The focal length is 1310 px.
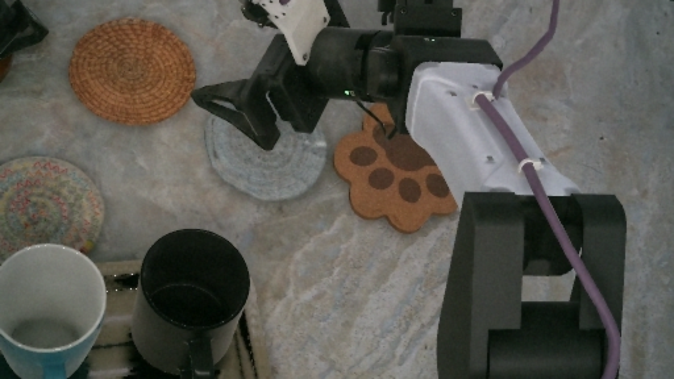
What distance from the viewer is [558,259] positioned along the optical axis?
0.768 metres

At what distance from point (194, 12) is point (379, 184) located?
0.770ft

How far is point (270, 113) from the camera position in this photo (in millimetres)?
1035

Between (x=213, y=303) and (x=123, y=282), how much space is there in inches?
2.91

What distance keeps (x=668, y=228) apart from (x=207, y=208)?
0.417 metres

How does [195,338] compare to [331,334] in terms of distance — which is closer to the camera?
[195,338]

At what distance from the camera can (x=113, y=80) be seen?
113.2 centimetres

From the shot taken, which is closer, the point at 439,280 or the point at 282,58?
the point at 282,58

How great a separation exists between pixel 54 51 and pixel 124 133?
9.9cm

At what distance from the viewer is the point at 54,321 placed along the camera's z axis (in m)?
1.014

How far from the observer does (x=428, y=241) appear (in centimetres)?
112.9

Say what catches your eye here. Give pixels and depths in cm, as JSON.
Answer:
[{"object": "orange brown round coaster", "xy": [105, 61], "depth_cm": 114.0}, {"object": "black cup", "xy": [187, 330], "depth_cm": 94.0}]

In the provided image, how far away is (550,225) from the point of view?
730mm

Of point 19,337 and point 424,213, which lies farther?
point 424,213

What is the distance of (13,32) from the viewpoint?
3.487ft

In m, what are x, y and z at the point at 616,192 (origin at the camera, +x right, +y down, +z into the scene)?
(0.254, 0.003, 1.194)

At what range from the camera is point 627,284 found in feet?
3.772

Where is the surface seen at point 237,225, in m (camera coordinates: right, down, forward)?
(-0.083, 0.030, 1.098)
